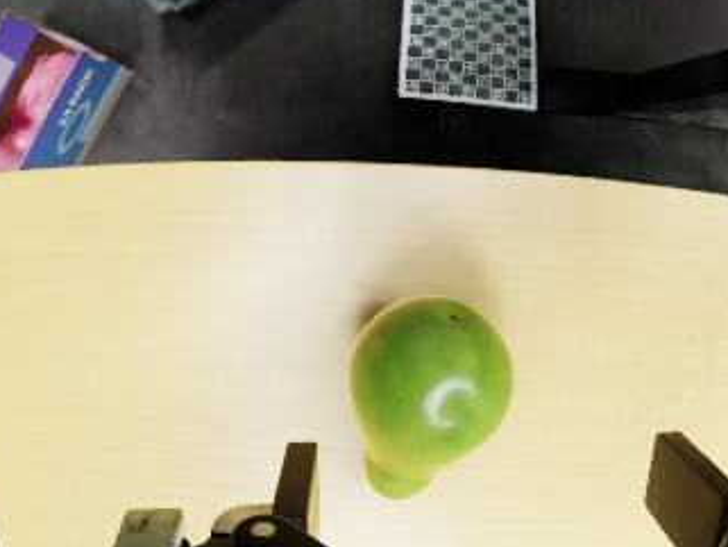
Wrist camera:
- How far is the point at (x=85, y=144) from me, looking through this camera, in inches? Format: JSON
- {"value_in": 38.1}
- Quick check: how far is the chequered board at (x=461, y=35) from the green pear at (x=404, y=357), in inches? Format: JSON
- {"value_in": 30.2}
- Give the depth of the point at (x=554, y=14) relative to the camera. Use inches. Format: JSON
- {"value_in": 38.9}
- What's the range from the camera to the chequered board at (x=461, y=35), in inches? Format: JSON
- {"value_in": 35.2}
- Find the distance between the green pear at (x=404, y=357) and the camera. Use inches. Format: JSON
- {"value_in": 9.2}
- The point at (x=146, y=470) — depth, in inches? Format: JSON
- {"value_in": 11.9}
